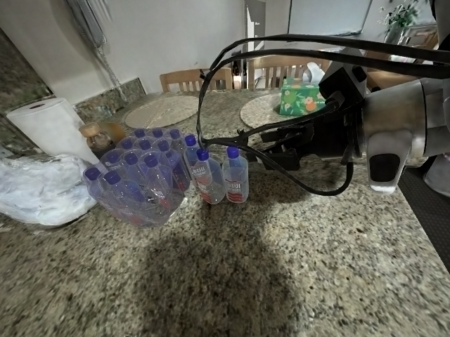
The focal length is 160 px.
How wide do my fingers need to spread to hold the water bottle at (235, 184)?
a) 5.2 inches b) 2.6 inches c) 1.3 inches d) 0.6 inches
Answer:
b) 2.6 inches
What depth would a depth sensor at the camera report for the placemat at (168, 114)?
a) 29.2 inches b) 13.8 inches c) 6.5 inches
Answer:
a) 29.2 inches
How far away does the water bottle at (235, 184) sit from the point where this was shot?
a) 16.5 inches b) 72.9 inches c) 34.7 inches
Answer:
a) 16.5 inches
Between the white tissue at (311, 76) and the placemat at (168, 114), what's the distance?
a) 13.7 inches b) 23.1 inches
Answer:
b) 23.1 inches
